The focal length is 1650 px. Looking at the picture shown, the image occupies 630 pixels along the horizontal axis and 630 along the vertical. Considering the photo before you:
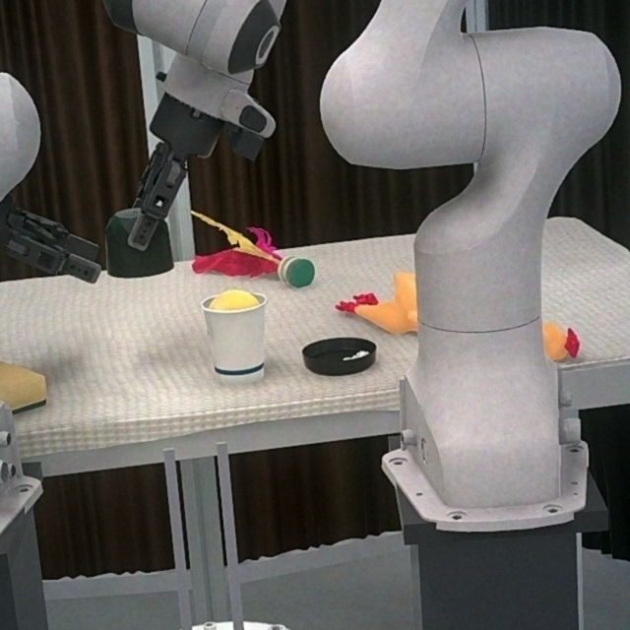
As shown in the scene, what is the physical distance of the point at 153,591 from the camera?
8.673 feet

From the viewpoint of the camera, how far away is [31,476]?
5.004ft

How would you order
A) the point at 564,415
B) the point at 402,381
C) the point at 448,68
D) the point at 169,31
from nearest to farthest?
the point at 448,68, the point at 402,381, the point at 169,31, the point at 564,415

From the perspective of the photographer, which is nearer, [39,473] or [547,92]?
[547,92]

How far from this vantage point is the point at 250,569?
104.40 inches

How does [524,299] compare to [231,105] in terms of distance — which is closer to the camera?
[524,299]

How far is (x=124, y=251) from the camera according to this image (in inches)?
71.82

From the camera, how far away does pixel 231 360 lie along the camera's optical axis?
176.9cm

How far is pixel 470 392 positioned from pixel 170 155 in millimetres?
547

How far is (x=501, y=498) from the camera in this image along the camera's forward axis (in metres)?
1.370

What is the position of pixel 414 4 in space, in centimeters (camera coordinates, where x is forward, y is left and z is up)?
(134.5, -8.2, 25.4)

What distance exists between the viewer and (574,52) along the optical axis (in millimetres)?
1369

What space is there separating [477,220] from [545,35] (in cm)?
16.4

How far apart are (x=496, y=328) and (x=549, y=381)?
71 millimetres

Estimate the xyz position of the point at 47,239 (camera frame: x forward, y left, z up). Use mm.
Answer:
(1801, 292, 82)

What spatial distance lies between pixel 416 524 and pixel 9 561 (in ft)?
1.119

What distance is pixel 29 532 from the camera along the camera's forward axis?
1.555 metres
